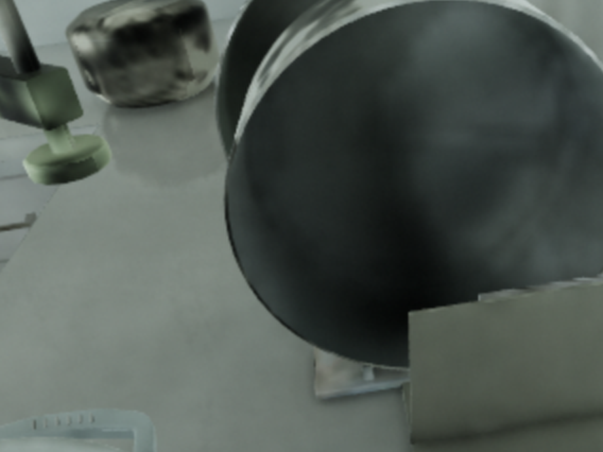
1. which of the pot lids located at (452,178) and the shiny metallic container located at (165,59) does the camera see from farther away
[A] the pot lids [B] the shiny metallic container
[B]
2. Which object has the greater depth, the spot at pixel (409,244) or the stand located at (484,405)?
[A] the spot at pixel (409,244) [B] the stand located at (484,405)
[A]
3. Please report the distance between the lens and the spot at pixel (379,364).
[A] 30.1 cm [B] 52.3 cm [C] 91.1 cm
[B]
